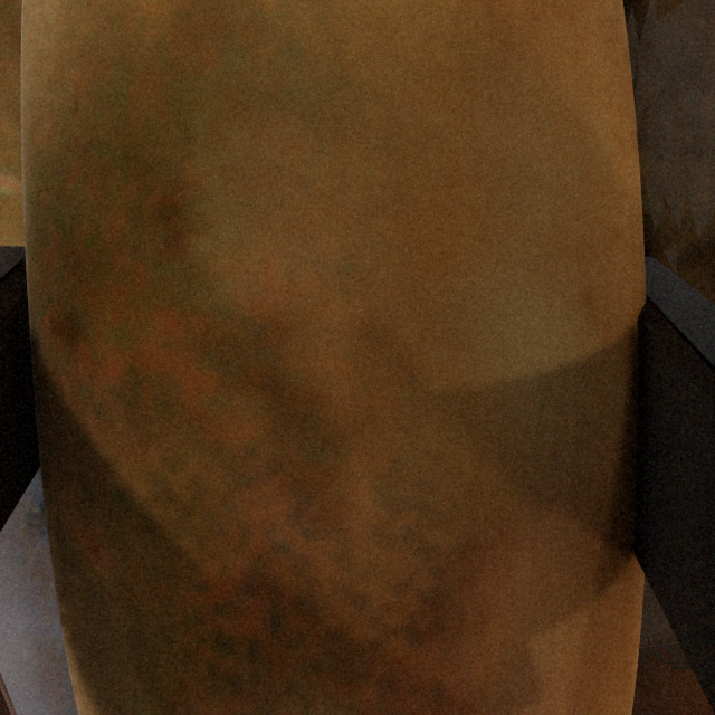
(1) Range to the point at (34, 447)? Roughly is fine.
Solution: 0.06 m
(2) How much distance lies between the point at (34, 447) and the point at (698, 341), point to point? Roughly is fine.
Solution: 0.05 m
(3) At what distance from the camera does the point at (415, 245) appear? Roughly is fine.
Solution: 0.05 m
